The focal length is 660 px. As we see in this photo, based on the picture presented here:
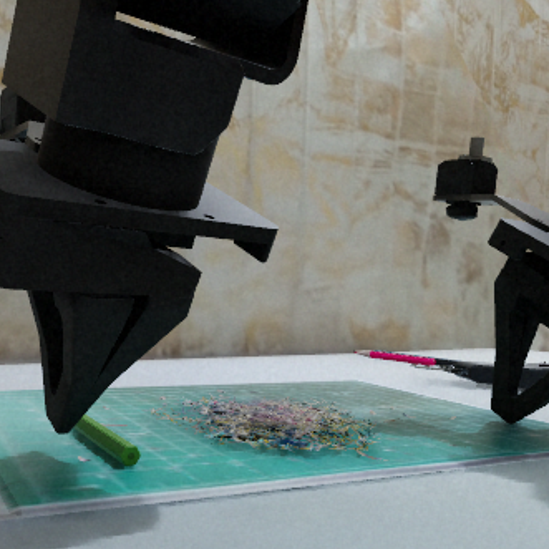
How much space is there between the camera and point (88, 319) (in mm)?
203

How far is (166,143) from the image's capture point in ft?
0.626

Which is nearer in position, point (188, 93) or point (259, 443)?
point (188, 93)

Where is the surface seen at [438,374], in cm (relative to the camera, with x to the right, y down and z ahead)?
(14.8, 9.2, 62.5)

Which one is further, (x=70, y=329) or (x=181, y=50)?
(x=70, y=329)

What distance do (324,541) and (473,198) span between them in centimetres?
25.2

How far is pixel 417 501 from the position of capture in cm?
23.0

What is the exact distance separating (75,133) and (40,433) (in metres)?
0.149

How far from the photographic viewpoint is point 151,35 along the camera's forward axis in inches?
7.12

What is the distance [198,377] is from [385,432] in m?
0.213

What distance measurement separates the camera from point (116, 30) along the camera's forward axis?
0.573 ft

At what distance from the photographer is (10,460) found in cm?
23.7

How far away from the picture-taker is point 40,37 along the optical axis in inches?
7.41

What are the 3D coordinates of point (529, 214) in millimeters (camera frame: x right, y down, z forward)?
(129, -30, 357)

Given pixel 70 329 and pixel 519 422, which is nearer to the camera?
pixel 70 329

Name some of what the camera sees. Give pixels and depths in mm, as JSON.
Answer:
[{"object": "green pencil", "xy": [125, 453], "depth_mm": 237}]

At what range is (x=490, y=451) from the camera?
0.303m

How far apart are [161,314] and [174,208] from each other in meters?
0.036
